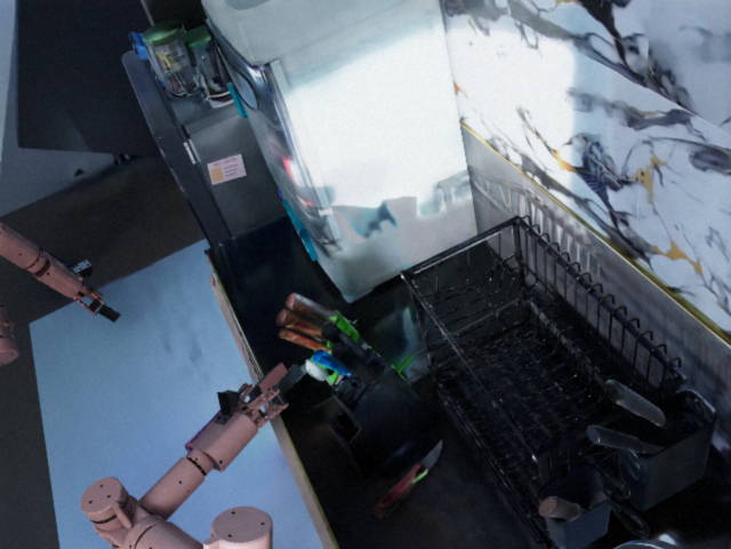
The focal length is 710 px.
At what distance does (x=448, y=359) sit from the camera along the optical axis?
52.32 inches

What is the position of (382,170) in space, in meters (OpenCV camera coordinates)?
(0.032, -0.199, 1.373)

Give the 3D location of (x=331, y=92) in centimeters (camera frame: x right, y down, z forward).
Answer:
(-5.8, -31.5, 123.1)

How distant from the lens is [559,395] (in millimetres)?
1253

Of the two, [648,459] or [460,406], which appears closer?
[648,459]

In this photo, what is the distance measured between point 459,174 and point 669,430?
687 mm

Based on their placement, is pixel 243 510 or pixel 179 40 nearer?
pixel 243 510

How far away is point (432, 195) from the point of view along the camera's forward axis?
4.780 feet

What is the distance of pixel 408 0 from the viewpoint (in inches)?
46.89

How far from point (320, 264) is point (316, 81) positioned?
1.715 feet

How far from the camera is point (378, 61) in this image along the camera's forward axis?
4.047 feet

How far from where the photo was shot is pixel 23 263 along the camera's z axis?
4.302 ft

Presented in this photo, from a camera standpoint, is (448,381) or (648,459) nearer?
(648,459)

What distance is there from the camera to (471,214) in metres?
1.539

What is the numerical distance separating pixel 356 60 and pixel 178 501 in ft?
2.491

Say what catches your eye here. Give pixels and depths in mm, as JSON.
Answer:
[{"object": "wooden knife", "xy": [283, 334], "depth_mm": 1153}, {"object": "black dish rack", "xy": [672, 368], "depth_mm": 913}, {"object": "black knife block", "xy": [382, 429], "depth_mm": 1193}]

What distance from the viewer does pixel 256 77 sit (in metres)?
1.175

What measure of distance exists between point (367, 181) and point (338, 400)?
442 mm
